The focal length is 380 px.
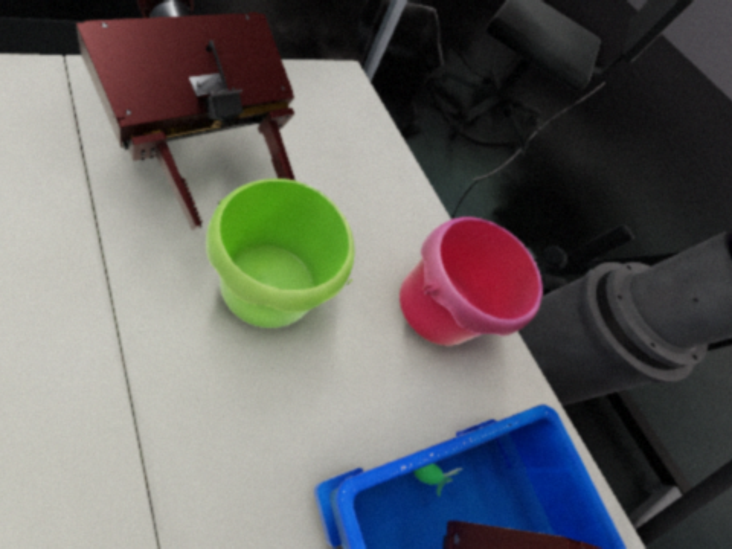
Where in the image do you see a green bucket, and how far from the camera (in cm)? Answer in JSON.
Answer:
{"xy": [256, 246], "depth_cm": 38.6}

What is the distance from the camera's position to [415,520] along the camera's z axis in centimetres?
32.3

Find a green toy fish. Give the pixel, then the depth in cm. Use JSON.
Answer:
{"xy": [430, 478], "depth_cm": 31.0}

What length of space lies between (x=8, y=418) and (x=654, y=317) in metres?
0.623

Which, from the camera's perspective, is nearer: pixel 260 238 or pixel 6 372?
pixel 6 372

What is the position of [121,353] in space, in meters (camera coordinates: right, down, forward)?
(-0.205, 0.066, 0.296)

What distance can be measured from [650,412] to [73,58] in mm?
1887

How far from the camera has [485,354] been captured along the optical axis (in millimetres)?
434

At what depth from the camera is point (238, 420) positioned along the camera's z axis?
307mm

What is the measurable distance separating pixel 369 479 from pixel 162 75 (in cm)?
34.5

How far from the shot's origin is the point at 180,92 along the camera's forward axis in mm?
303

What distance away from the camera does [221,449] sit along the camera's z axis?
292 millimetres

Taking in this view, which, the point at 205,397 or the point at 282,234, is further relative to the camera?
the point at 282,234

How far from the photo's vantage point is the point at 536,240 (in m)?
1.719

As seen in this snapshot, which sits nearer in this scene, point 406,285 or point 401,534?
point 401,534

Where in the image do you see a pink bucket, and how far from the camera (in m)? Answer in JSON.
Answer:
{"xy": [467, 293], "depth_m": 0.458}

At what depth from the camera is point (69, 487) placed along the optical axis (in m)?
0.245

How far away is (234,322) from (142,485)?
5.61 inches

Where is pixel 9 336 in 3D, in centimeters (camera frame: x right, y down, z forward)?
(-28.0, 4.9, 26.9)

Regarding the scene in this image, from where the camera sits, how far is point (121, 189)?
1.179 feet
